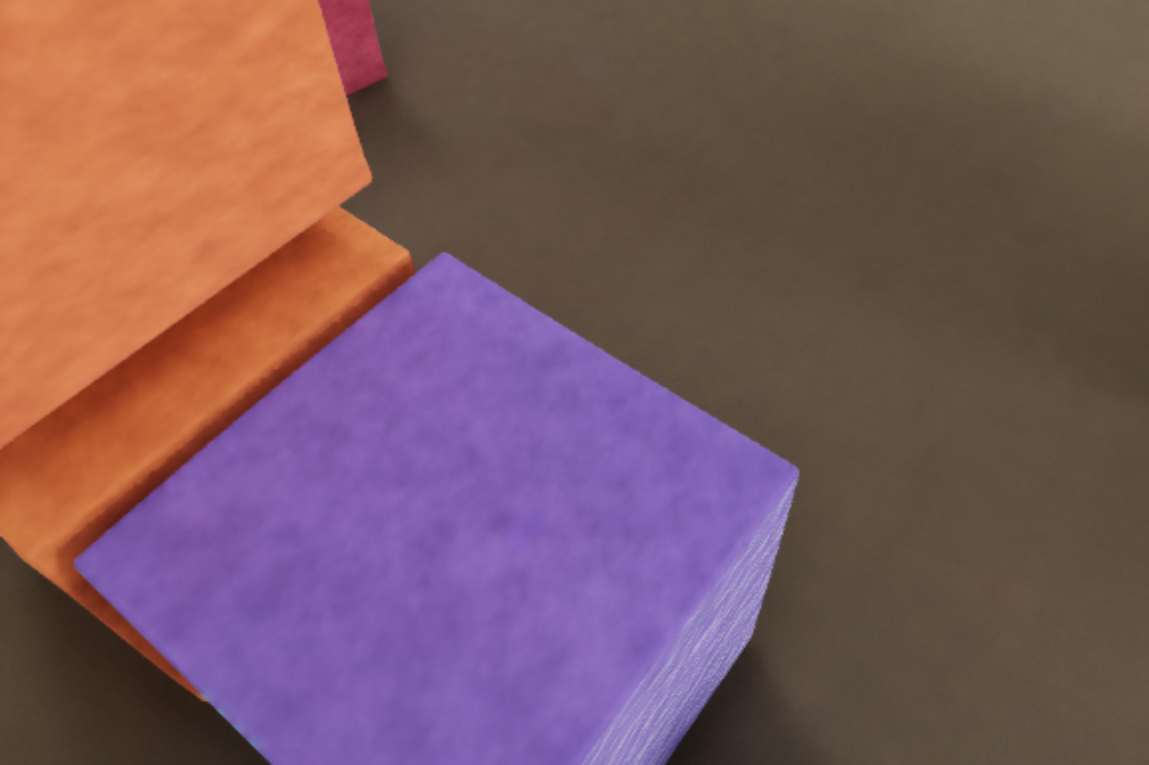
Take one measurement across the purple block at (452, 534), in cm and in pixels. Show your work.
Physical size ≈ 7.7 cm
Edges: (292, 374), (671, 753)
Size in the image = √((671 − 292)² + (753 − 374)²) = 536 px
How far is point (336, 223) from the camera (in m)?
0.137
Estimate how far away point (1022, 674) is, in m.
0.157
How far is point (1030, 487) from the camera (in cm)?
17.9
